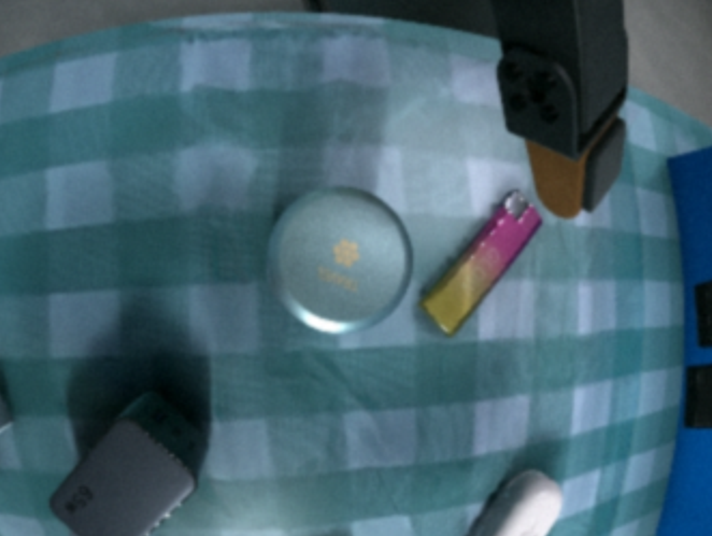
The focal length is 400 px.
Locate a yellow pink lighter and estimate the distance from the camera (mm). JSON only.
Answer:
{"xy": [523, 220], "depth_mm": 192}

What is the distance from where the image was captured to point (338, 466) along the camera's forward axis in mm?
174

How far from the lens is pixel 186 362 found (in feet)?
0.524

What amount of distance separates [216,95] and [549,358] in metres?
0.217

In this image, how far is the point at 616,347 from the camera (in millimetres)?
216

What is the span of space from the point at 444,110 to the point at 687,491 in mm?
335

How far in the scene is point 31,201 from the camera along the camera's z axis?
0.483ft

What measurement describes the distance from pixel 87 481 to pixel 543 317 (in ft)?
0.755

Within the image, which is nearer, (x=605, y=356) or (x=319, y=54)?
(x=319, y=54)

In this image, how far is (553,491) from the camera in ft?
0.574

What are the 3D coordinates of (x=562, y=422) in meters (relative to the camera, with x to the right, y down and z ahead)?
(0.125, 0.086, 0.204)

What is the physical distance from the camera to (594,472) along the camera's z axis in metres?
0.211

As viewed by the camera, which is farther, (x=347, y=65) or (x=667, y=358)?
(x=667, y=358)

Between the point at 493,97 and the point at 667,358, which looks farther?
the point at 667,358

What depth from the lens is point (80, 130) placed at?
0.154m

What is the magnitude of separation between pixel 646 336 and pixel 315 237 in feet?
0.800

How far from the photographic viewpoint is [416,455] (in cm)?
18.3

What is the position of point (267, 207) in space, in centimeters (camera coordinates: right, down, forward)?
(-3.8, -2.7, 17.3)
